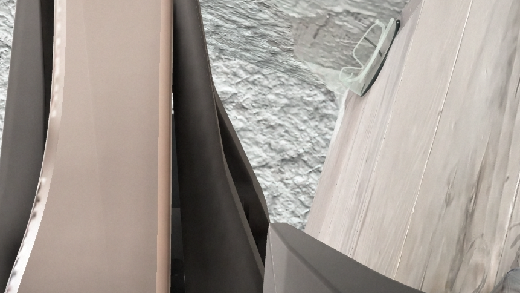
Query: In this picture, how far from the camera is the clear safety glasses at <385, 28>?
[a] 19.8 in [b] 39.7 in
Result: [b]
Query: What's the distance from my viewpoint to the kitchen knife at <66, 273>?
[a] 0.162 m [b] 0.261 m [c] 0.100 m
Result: [c]
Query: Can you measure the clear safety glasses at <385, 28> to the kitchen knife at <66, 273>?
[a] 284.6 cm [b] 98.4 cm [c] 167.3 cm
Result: [b]
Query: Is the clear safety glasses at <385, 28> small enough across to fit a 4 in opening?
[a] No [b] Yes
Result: [b]
